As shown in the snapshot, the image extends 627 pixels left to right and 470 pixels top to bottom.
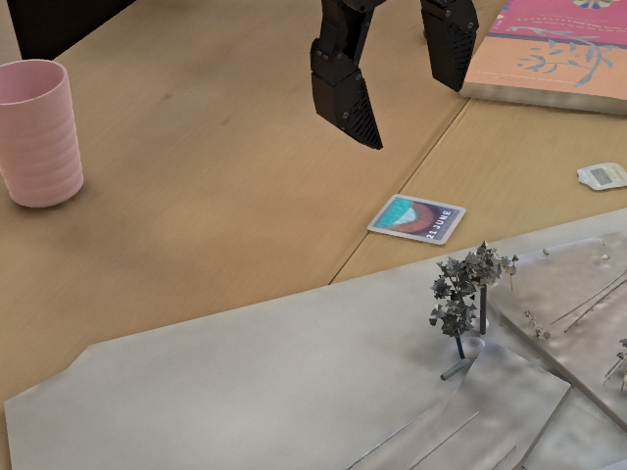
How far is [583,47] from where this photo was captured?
41.53 inches

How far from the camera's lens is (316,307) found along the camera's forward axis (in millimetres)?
795

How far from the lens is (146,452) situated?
2.278 ft

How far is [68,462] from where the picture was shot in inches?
27.26

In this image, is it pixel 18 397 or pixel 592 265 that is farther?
pixel 592 265

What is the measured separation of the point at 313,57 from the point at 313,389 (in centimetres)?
21.8

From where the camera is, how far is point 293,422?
70.4cm

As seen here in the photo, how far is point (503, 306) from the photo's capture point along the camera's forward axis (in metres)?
0.77

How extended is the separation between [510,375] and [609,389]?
61mm

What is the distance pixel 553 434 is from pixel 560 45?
1.630 ft

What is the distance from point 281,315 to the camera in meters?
0.79

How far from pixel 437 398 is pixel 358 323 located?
92 mm

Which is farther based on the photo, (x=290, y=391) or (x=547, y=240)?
(x=547, y=240)

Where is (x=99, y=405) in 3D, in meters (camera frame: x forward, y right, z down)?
(0.732, -0.139, 0.111)

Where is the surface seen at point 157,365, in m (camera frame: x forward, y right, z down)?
(0.760, -0.106, 0.088)

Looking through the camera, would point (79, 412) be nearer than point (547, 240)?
Yes

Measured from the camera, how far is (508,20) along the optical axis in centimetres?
111.7
